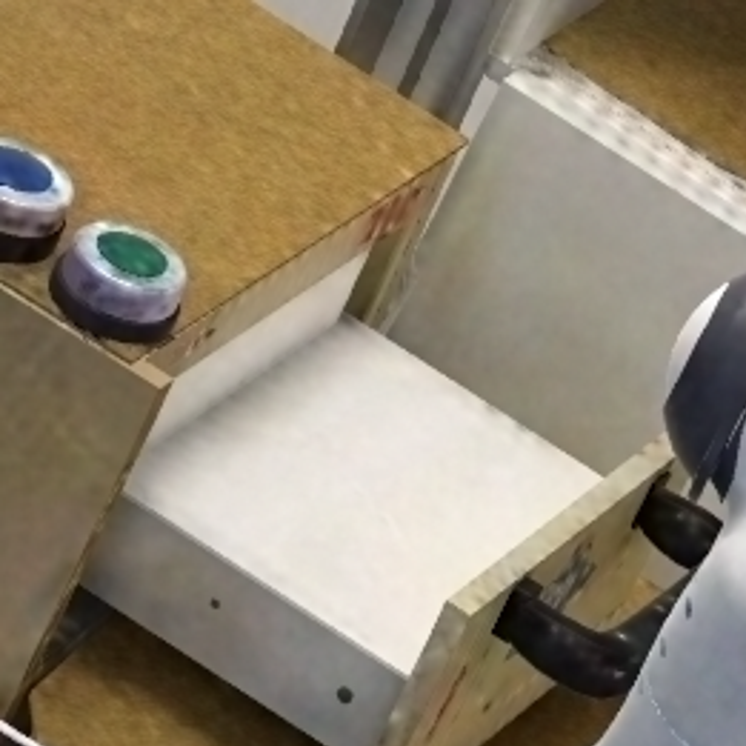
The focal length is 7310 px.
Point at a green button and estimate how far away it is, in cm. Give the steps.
Pixel: (127, 244)
Edges: (97, 242), (167, 265)
Size in the image = sqrt((167 - 97)^2 + (265 - 242)^2) = 74 px
True size ≈ 4.0 cm
Depth = focal length * true size / size in the image = 7310 * 4.0 / 74 = 395.1 cm
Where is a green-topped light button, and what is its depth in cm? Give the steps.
Pixel: (132, 301)
Edges: (57, 257), (180, 306)
Size in the image = sqrt((180 - 57)^2 + (306 - 257)^2) = 132 px
True size ≈ 7.3 cm
Depth = focal length * true size / size in the image = 7310 * 7.3 / 132 = 404.3 cm
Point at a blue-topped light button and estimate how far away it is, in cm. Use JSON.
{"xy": [24, 235], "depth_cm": 397.3}
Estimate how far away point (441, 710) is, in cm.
404.2
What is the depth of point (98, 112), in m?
4.149
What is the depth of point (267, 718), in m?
4.125
